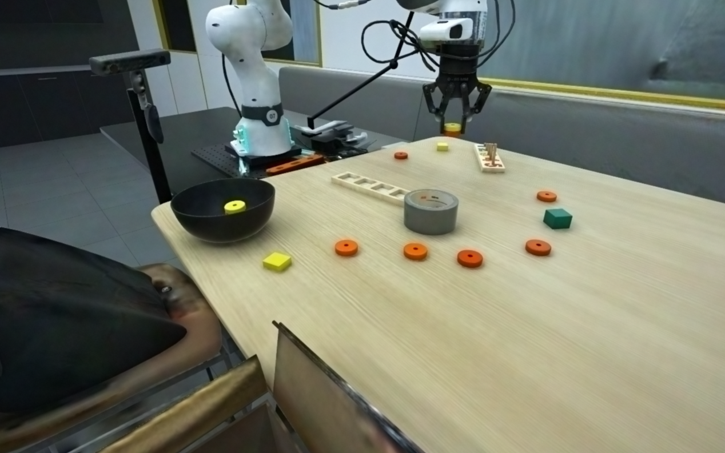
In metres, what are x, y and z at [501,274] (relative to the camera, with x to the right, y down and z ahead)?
(0.201, 0.070, 0.547)

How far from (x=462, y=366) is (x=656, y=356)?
212 mm

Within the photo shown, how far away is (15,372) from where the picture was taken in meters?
0.598

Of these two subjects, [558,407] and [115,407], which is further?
[115,407]

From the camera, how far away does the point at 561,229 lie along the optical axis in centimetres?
66.8

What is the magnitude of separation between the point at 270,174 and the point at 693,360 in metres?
0.937

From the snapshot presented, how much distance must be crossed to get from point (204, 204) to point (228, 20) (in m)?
0.502

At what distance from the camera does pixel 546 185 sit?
854 mm

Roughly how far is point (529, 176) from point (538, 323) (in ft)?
1.786

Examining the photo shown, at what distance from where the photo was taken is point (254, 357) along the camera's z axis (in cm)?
38.8

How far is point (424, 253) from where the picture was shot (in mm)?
580

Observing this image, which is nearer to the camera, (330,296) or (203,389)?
(203,389)

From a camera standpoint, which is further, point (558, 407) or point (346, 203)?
point (346, 203)

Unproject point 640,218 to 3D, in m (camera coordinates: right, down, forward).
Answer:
(0.516, -0.015, 0.702)

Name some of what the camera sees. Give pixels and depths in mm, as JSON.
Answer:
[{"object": "grey tape roll", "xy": [438, 209], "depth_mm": 630}, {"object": "cardboard box", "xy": [306, 403], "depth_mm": 328}, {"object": "wooden peg board", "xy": [491, 161], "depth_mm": 965}, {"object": "black bowl", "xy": [206, 225], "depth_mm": 584}]

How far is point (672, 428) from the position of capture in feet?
1.101

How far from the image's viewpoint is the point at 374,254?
23.59 inches

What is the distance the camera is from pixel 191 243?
63.7 cm
